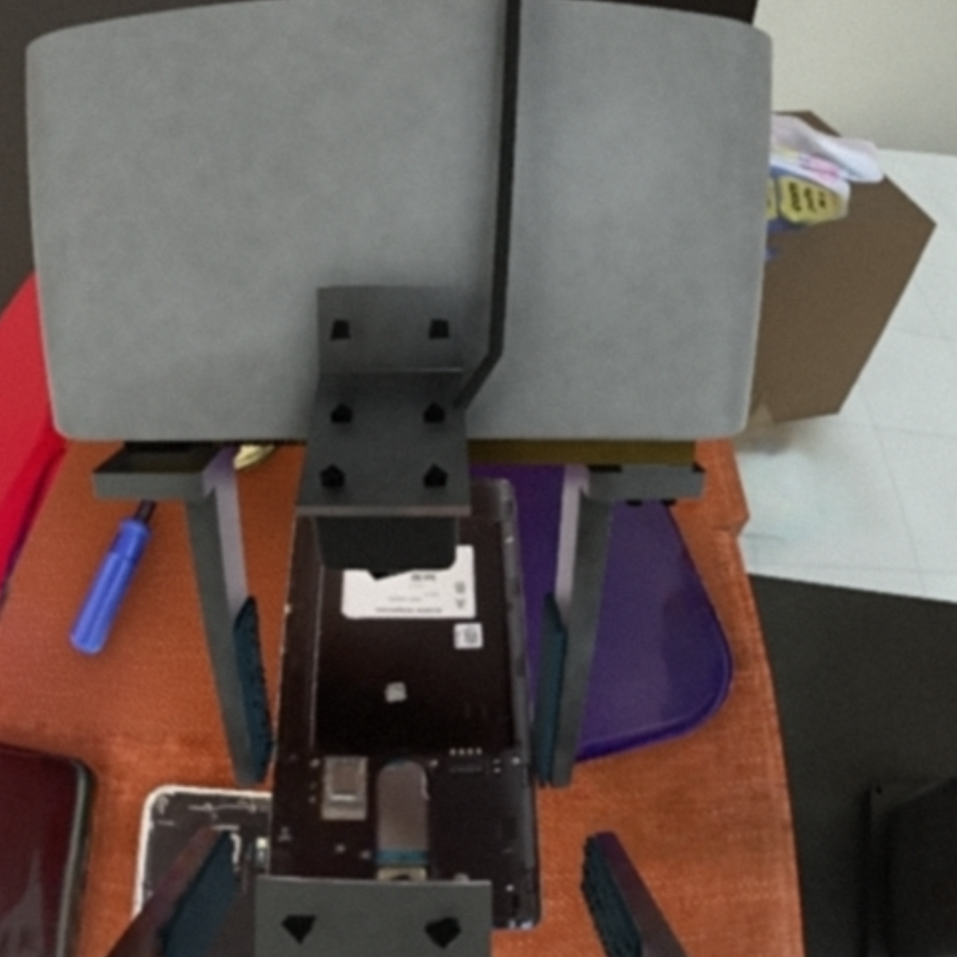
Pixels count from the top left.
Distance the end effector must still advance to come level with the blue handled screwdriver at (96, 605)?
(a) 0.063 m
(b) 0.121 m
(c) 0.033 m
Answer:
(b) 0.121 m
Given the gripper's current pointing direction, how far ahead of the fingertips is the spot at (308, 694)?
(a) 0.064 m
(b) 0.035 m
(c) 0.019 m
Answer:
(b) 0.035 m
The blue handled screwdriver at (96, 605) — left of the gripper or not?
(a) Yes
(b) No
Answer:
(a) Yes
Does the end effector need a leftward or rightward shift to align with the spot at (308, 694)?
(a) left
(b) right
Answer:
(a) left
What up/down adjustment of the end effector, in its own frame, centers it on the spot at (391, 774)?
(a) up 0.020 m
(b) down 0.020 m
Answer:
(a) up 0.020 m
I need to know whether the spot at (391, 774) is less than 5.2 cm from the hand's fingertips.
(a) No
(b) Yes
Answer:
(b) Yes
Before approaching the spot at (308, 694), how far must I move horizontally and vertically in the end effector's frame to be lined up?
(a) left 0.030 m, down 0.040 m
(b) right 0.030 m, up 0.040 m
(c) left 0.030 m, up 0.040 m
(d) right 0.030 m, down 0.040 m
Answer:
(c) left 0.030 m, up 0.040 m
